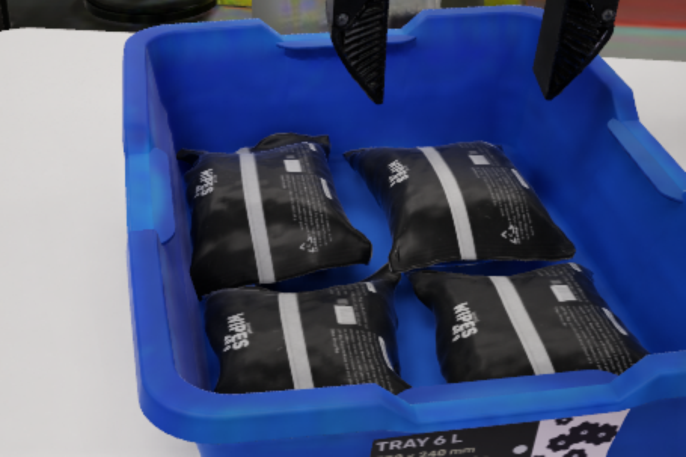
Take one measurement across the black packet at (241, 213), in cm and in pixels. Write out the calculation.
Physical size ≈ 7.0 cm
Opposite edges: (191, 224), (335, 193)
Apparent size = √((335 − 191)² + (224 − 193)²) = 147 px
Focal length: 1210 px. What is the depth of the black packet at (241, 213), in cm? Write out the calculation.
Depth = focal length × physical size / apparent size = 1210 × 7.0 / 147 = 57.6 cm
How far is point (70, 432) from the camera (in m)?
0.482
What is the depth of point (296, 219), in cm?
55.6
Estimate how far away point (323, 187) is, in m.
0.579
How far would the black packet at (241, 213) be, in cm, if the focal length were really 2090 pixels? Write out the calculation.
Depth = focal length × physical size / apparent size = 2090 × 7.0 / 147 = 99.5 cm
